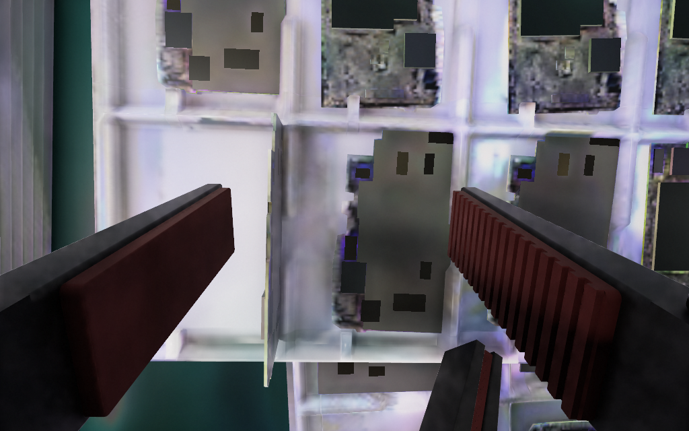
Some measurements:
Q1. Depth difference? the spot at column 540, row 17 vs. the circuit board at column 268, row 302.
A1. 4.3 centimetres

Q2. Estimate, in the real 3D scene, the distance from the circuit board at column 268, row 302 to the spot at column 531, row 382.
A2. 15.6 centimetres

Q3. Give the depth of the spot at column 468, row 281 relative to the camera.
A3. 10.1 centimetres

Q4. Find the depth of the spot at column 341, row 256.
A4. 17.4 centimetres

Q5. Is it the spot at column 547, row 364 or the spot at column 445, row 29 that's closer to the camera?
A5. the spot at column 547, row 364

Q6. what depth is the spot at column 279, row 327 at
A6. 17.1 centimetres

